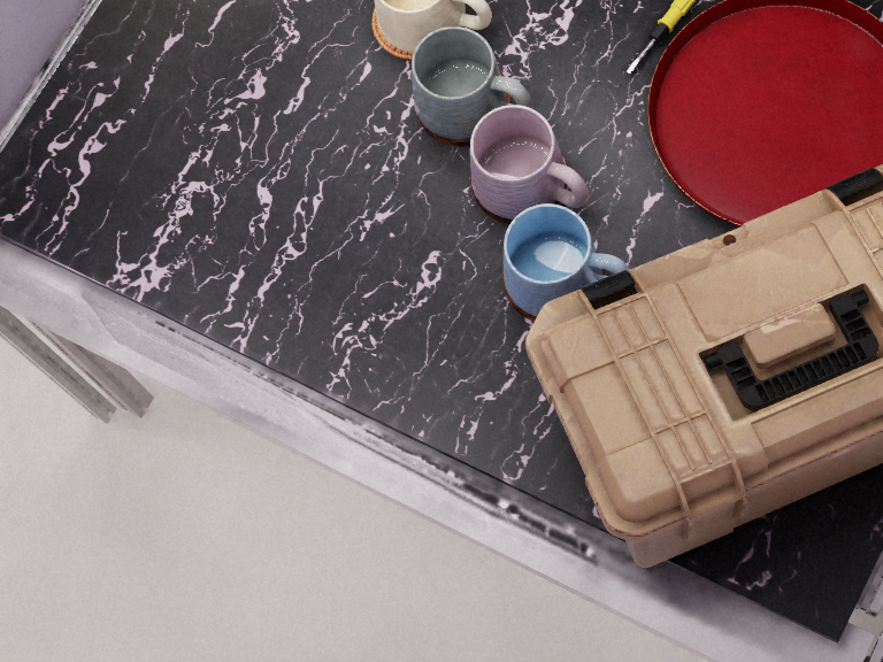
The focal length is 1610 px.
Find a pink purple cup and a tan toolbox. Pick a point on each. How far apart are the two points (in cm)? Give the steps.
Pink purple cup: pixel (505, 168), depth ~ 179.7 cm
Tan toolbox: pixel (780, 322), depth ~ 148.4 cm
Difference across the image ~ 29.6 cm
Depth difference = 179.7 - 148.4 = 31.3 cm
Distance = sqrt(difference across the image**2 + depth difference**2) = sqrt(29.6**2 + 31.3**2) = 43.1 cm
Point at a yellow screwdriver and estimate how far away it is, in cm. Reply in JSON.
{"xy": [672, 16], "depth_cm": 183.7}
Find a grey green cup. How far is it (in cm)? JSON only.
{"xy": [450, 54], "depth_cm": 183.3}
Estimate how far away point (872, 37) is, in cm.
180.9
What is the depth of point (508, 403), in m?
1.725
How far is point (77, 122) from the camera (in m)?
1.911
